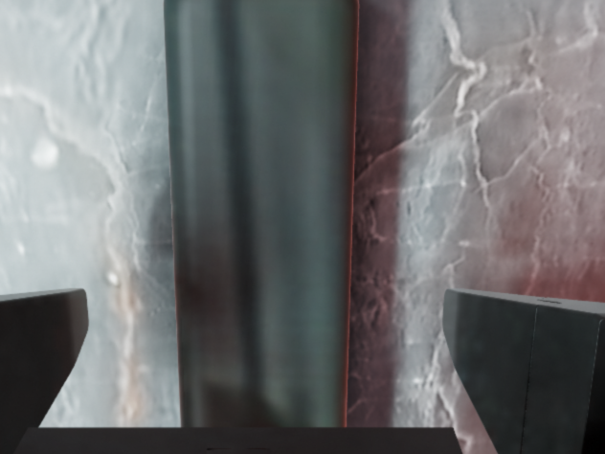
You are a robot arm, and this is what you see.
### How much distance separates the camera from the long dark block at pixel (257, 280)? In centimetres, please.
18 cm

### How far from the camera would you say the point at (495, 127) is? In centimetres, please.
20 cm

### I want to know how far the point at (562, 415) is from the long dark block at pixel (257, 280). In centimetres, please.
8 cm

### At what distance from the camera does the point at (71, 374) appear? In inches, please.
9 in

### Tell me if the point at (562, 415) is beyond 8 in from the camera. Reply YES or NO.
NO

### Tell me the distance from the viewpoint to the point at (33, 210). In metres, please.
0.20 m

